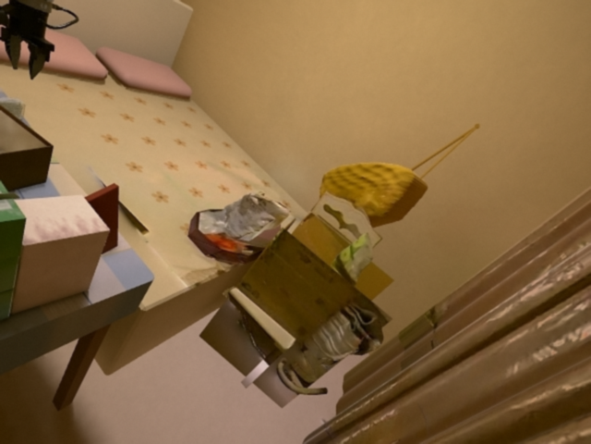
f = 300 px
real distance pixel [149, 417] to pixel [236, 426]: 37.7cm.
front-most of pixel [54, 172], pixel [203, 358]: Pixel [54, 172].
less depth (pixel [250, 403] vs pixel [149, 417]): Pixel [149, 417].
